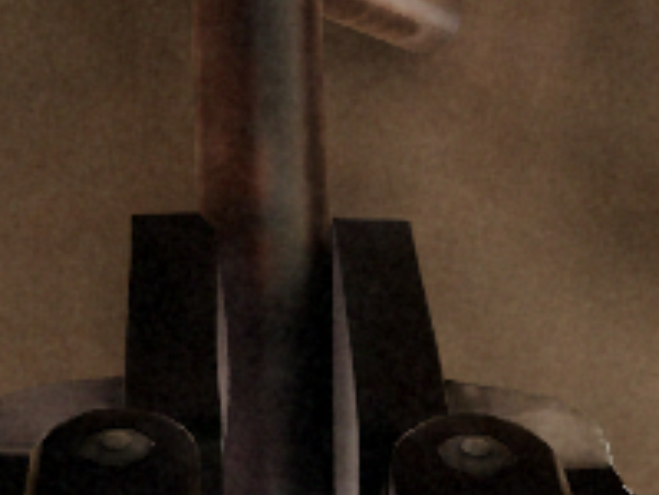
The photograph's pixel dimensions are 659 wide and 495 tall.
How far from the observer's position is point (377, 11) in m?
0.20

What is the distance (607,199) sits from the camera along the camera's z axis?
199 mm

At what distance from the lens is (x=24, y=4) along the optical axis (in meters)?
0.24

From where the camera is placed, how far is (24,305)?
0.24m

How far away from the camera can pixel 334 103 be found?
21.8 cm

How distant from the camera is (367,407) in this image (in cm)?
15.2

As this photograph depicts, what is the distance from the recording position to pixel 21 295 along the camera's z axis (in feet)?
0.78

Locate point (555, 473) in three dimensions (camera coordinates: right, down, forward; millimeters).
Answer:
(15, 15, 140)

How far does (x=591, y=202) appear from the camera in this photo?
7.89 inches

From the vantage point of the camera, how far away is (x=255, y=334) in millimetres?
174

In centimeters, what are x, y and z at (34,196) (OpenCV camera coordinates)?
(-3.5, -0.6, 23.9)

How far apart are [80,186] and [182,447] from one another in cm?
10.0

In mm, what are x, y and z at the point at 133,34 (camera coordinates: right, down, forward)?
(-23, -25, 234)
